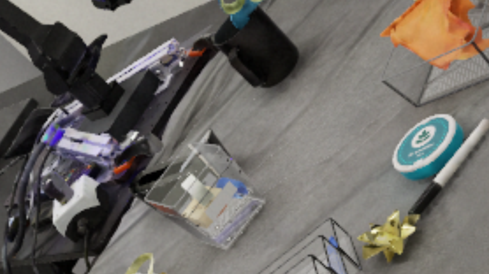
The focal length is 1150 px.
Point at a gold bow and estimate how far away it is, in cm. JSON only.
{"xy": [386, 239], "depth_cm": 115.4}
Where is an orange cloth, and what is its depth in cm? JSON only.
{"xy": [442, 16], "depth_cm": 127.6}
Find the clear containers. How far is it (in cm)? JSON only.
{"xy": [321, 271], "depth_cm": 107.0}
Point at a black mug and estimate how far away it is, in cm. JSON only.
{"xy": [277, 53], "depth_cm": 162.5}
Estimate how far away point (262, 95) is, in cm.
167.4
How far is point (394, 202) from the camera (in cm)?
122.9
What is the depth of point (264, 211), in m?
1.441
